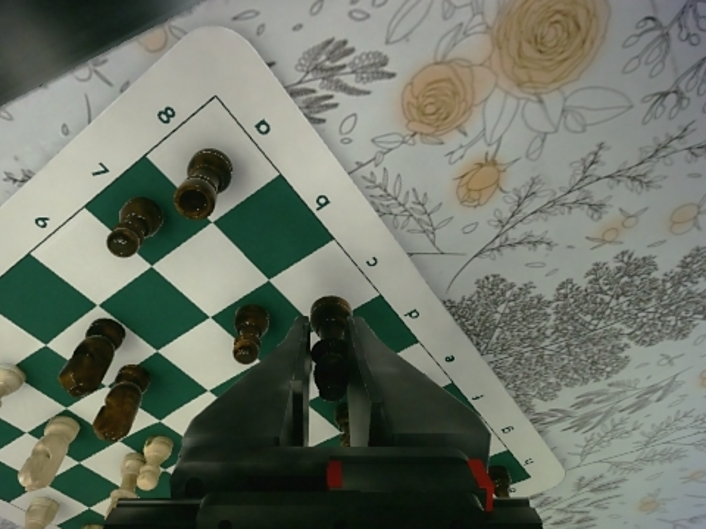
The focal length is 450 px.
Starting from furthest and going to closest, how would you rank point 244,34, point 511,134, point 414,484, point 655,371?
1. point 655,371
2. point 511,134
3. point 244,34
4. point 414,484

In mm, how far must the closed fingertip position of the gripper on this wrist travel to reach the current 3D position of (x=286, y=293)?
47

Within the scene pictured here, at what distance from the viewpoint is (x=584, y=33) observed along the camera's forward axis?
16.0cm

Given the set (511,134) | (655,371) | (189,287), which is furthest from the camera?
(655,371)

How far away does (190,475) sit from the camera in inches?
3.38

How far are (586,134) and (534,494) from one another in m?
0.249

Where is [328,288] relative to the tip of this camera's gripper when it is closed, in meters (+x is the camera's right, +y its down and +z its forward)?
(-0.003, -0.023, 0.036)

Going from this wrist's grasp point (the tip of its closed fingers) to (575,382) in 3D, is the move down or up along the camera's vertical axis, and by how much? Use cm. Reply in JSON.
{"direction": "down", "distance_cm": 3.2}

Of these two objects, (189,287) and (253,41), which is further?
(189,287)

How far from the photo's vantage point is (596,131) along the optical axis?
18.0 cm

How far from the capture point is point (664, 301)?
0.231m

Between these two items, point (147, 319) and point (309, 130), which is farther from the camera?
point (147, 319)

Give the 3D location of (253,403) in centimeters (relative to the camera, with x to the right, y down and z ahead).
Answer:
(-2.4, 3.3, 10.5)

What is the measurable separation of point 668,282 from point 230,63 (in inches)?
8.66

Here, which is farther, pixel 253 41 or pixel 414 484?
pixel 253 41

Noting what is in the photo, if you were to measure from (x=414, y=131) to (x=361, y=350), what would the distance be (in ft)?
0.289

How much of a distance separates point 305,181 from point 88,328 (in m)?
0.126

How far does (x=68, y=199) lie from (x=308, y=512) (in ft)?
0.531

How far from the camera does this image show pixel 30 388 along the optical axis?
0.231m

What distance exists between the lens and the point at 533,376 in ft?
0.835

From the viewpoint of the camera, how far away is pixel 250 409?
0.337 feet

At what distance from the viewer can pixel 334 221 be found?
189 mm

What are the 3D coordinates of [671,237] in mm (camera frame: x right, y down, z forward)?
(141, -12, 210)

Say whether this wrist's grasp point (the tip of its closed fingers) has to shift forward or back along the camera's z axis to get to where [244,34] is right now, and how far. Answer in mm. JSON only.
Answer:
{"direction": "back", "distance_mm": 22}

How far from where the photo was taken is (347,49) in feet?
0.512

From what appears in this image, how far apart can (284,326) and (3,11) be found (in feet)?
0.543

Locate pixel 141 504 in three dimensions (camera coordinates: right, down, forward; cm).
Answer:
(-4.1, 4.7, 8.4)
